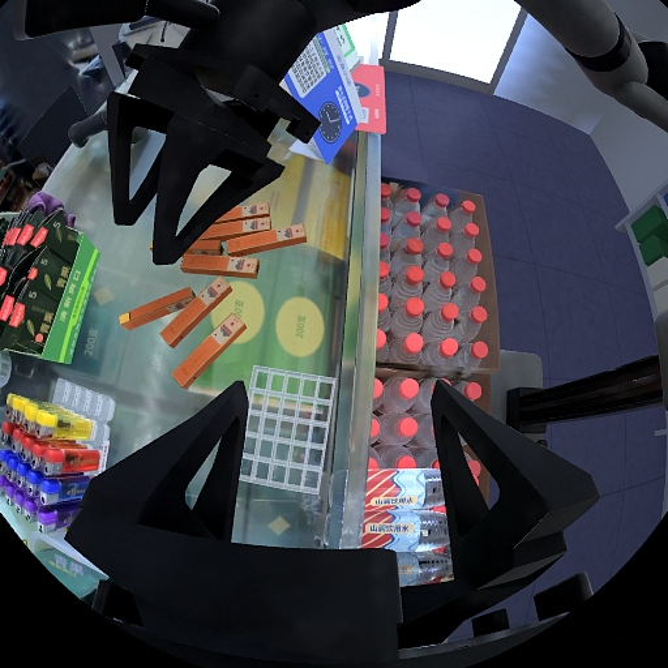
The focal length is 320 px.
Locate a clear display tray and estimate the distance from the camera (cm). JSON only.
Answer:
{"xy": [89, 409], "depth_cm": 24.8}

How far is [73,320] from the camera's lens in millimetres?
267

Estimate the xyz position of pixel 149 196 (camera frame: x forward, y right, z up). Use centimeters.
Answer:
(16.1, -11.2, 8.4)

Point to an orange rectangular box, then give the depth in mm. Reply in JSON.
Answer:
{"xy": [193, 369], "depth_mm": 263}

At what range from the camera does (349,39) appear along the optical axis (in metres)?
0.39

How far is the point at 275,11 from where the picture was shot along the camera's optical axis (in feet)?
0.28

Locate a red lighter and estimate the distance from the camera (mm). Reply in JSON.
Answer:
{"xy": [80, 461], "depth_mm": 204}

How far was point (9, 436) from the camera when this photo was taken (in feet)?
0.56

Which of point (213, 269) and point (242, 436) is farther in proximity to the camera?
point (213, 269)

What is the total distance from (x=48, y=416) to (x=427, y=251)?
0.69 meters

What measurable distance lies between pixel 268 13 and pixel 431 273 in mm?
586

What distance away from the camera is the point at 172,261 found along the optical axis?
0.15 meters

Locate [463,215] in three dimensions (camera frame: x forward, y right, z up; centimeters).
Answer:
(63.9, 28.7, 26.1)

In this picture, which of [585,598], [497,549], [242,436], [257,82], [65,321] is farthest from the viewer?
[65,321]

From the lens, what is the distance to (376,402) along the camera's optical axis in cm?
53.2

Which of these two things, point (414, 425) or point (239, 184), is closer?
point (239, 184)

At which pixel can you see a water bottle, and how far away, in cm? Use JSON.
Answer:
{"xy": [399, 428], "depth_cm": 48.7}

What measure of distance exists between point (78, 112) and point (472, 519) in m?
1.94

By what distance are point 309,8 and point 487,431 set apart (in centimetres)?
19.5

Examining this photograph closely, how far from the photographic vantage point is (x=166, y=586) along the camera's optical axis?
0.04 meters

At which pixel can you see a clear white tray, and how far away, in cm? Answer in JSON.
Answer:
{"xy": [299, 398], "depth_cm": 26.5}

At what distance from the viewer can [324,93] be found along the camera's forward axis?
299 mm
